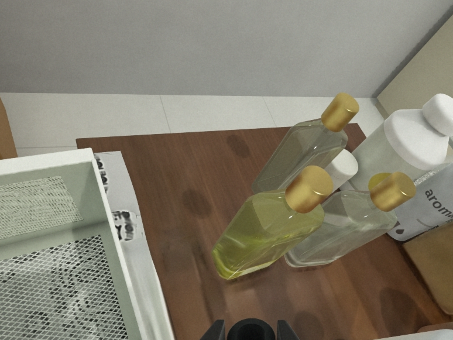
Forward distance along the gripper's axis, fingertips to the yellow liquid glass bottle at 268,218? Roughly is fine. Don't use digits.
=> Thirteen centimetres.
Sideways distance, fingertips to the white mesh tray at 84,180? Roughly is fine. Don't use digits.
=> Thirteen centimetres to the left.
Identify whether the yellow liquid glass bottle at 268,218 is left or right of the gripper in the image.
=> Right.
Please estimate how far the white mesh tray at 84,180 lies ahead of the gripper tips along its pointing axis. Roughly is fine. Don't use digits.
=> Thirteen centimetres.
